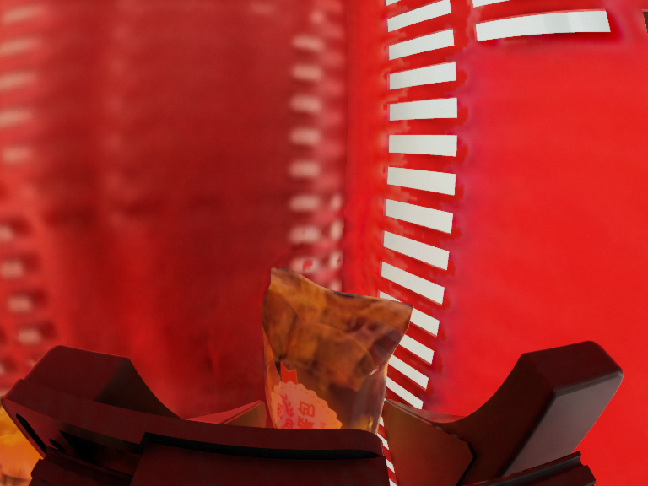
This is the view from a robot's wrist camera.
**What's the distance to the spot at <470, 457> from the camera position?
[A] 9 centimetres
[B] 15 centimetres
[C] 25 centimetres
[D] 6 centimetres**
[D]

**From the viewpoint of this shot, is the spot at <199, 329> under 30 centimetres away?
[A] No
[B] Yes**
[B]

**Determine whether the spot at <620, 342> or the spot at <443, 208> is closer to the camera.
[A] the spot at <620, 342>
[B] the spot at <443, 208>**
[A]

